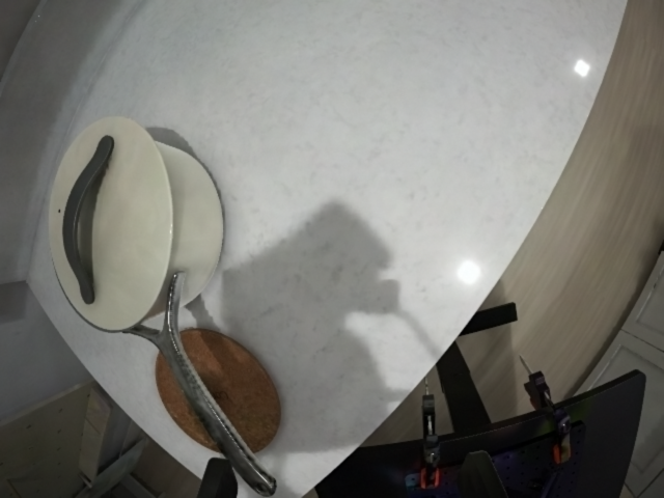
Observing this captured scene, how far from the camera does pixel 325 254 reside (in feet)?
1.041

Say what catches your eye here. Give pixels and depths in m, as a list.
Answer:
- cream lid (106,268): 0.240 m
- cream pot (195,272): 0.285 m

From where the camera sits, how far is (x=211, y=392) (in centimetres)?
34.9

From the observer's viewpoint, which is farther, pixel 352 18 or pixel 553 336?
pixel 553 336

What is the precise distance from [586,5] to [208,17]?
49.5 cm

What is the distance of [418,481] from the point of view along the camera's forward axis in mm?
396

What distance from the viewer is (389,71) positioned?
0.290 meters

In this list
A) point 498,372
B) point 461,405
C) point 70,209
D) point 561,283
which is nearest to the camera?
point 70,209

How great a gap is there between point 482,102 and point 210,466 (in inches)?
13.71

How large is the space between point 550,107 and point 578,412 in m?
0.442

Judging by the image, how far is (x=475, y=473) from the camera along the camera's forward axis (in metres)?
0.084

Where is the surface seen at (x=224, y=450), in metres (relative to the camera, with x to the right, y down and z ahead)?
(-0.090, 0.169, 0.222)

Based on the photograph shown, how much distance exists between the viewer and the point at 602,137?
3.283ft

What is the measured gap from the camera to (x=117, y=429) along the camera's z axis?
129.8cm

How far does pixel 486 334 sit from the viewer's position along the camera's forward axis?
1175 mm

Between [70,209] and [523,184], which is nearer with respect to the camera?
[70,209]

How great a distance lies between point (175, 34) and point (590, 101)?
1.723 ft

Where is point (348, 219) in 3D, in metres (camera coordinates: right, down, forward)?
(0.016, -0.029, 0.310)
